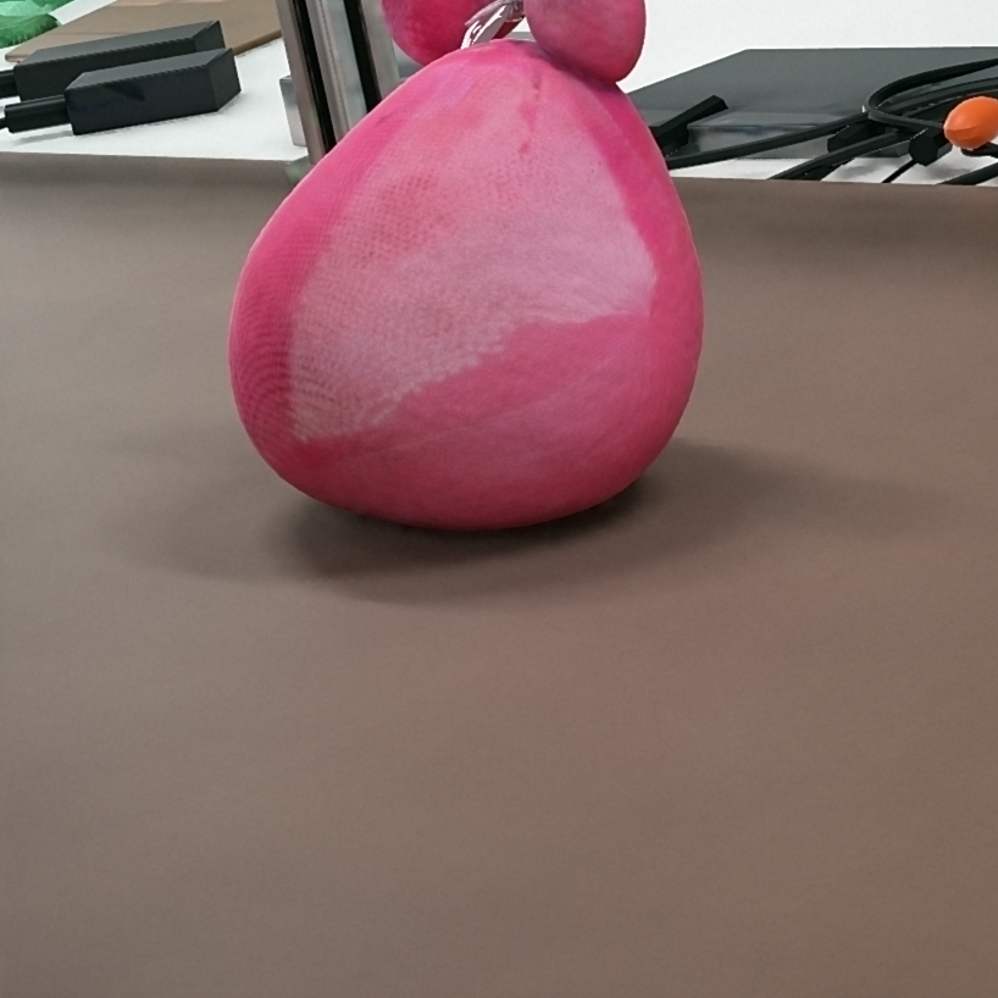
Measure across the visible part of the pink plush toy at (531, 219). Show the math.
Actual span ~ 13.9 cm
Edges: (284, 201), (691, 232)
Span in pixels = sqrt((691 - 284)**2 + (232 - 201)**2) = 408 px
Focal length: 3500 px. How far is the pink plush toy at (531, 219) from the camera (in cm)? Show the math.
Distance = focal length * actual span / span in pixels = 3500 * 13.9 / 408 = 119.2 cm
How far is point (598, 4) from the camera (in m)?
1.173
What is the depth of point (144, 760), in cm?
103.6
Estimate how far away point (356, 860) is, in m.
0.934
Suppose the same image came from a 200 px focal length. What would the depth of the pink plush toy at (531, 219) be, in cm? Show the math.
Distance = focal length * actual span / span in pixels = 200 * 13.9 / 408 = 6.8 cm
